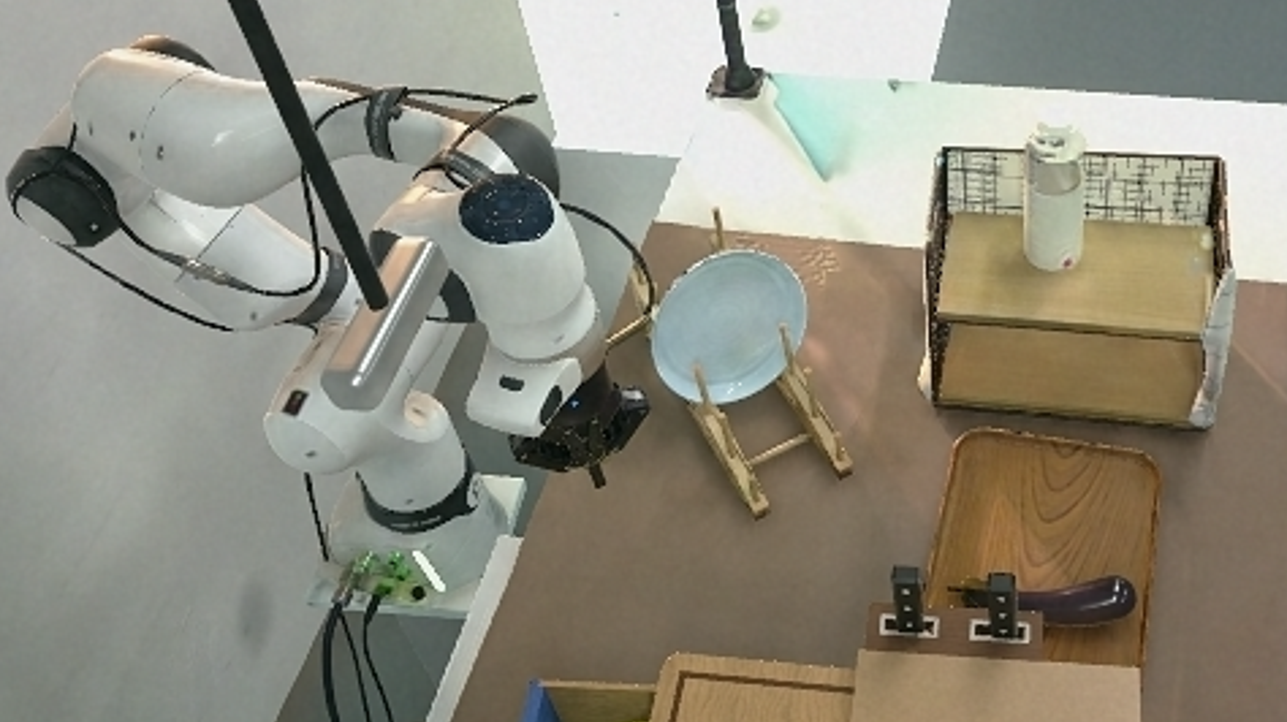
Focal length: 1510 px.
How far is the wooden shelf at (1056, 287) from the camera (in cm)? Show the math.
Physical size: about 33.0 cm
Opposite edges: (923, 282), (1234, 294)
Size in pixels = sqrt((1234 - 923)^2 + (294 - 282)^2) = 311 px
Distance = focal length * physical size / size in pixels = 1510 * 33.0 / 311 = 160.2 cm
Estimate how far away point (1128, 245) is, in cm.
163.4
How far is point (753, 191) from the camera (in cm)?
198.9
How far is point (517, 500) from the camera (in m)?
1.817
